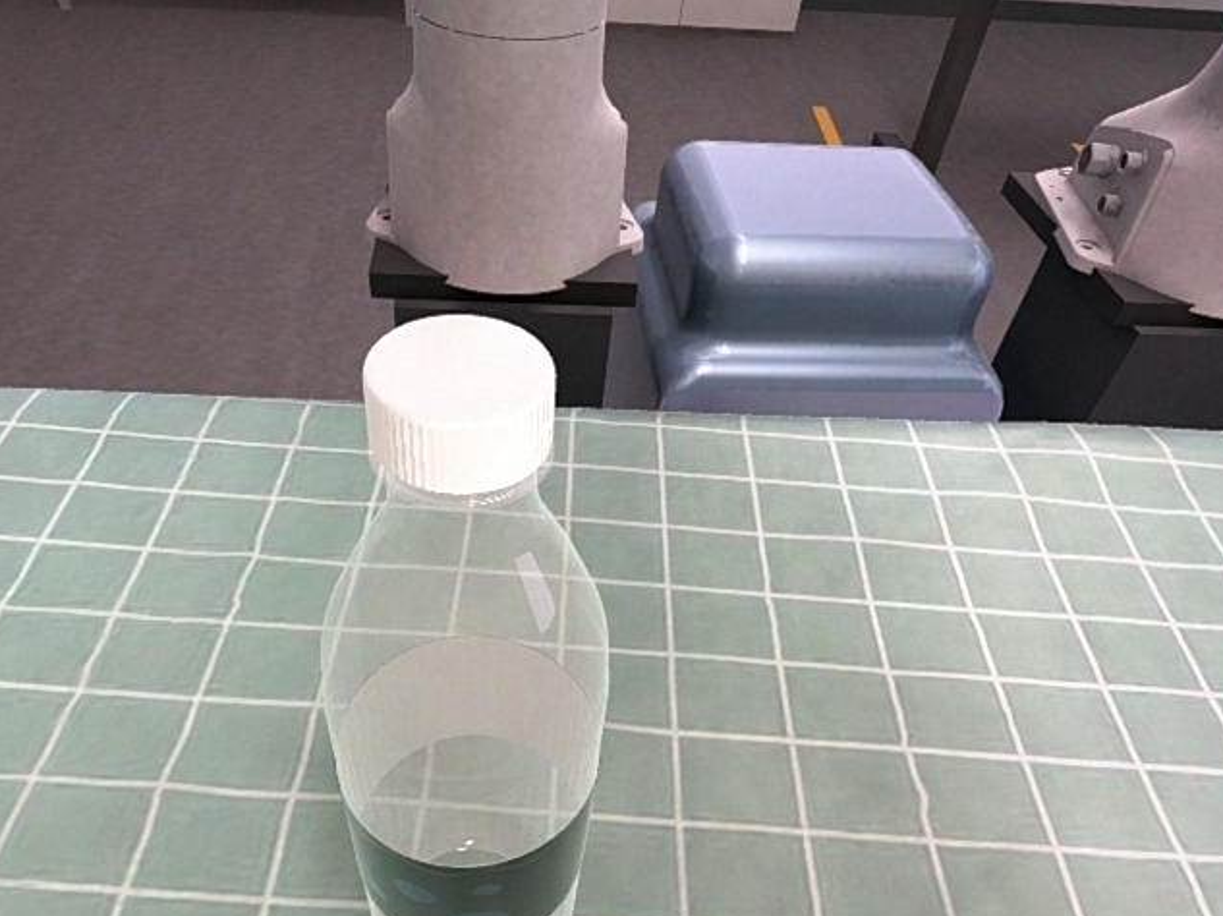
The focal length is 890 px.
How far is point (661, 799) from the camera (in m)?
0.34
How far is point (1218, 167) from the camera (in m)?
0.56
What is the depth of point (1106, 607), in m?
0.42
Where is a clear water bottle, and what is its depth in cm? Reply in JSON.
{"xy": [489, 661], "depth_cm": 15.8}
